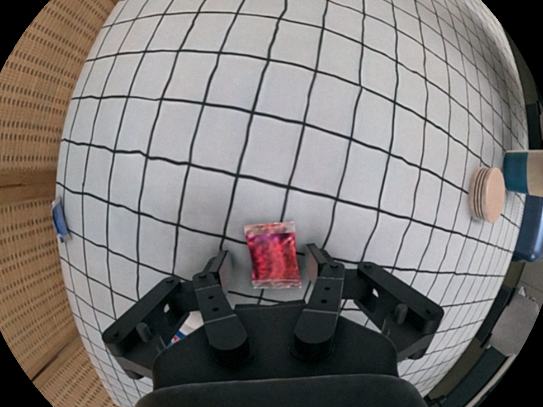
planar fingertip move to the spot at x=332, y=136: right 48 mm, then up 93 mm
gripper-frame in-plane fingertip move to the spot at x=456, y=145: right 196 mm, then up 102 mm
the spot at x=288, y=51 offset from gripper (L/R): right 16 mm
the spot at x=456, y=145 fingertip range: 221 mm
